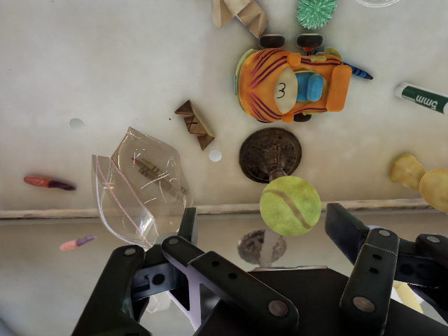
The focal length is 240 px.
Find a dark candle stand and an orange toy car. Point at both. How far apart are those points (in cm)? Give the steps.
Dark candle stand: pixel (256, 157), depth ≈ 34.4 cm
Orange toy car: pixel (302, 93), depth ≈ 27.0 cm
Gap across the image ≈ 8.0 cm
Depth gap = 34.4 - 27.0 = 7.4 cm
Distance = √(gap across the image² + depth gap²) = √(8.0² + 7.4²) = 10.9 cm
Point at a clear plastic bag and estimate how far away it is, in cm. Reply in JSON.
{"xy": [125, 202], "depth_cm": 26.1}
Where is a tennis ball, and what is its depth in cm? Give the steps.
Pixel: (297, 209)
Edges: (259, 206), (321, 206)
Span in pixels = 321 - 259 = 62 px
Actual span ≈ 6.1 cm
Depth = focal length · actual span / span in pixels = 240 · 6.1 / 62 = 23.6 cm
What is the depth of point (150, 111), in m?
0.323
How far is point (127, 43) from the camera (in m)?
0.281
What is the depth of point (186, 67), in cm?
29.5
